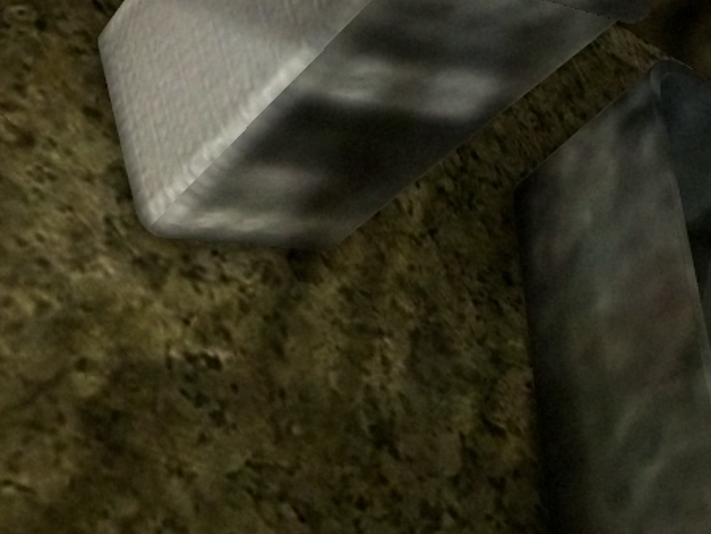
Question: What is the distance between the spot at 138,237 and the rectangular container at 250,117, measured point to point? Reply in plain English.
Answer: The distance is about 2.3 inches.

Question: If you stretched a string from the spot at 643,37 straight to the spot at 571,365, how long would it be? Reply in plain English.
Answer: About 19.4 inches.

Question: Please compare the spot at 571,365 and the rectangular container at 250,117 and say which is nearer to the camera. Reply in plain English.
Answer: The rectangular container at 250,117 is the nearer one.

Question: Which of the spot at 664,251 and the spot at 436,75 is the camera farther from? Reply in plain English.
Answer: The spot at 664,251 is further away.

